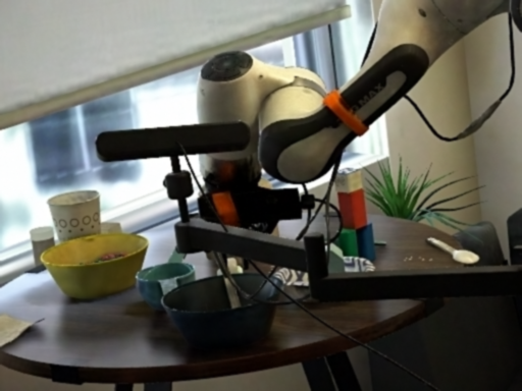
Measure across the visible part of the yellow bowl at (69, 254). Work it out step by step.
True size ≈ 14.9 cm
Edges: (51, 274), (144, 258)
Size in pixels = √((144 - 51)² + (274 - 258)²) = 94 px
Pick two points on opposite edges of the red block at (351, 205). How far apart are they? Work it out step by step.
True size ≈ 6.0 cm
Edges: (350, 192), (355, 229)
Size in pixels = √((355 - 350)² + (229 - 192)²) = 37 px
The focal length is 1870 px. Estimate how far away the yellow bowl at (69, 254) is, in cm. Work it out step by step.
Distance = focal length × true size / size in pixels = 1870 × 14.9 / 94 = 296.4 cm
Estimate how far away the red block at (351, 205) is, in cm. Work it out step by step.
Distance = focal length × true size / size in pixels = 1870 × 6.0 / 37 = 303.2 cm
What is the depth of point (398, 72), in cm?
239.2
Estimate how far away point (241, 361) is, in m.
2.58
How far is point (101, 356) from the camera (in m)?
2.66
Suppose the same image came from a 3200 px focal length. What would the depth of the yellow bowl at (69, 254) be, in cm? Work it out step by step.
Distance = focal length × true size / size in pixels = 3200 × 14.9 / 94 = 507.2 cm
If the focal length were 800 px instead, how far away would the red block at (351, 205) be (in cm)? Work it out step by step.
Distance = focal length × true size / size in pixels = 800 × 6.0 / 37 = 129.7 cm
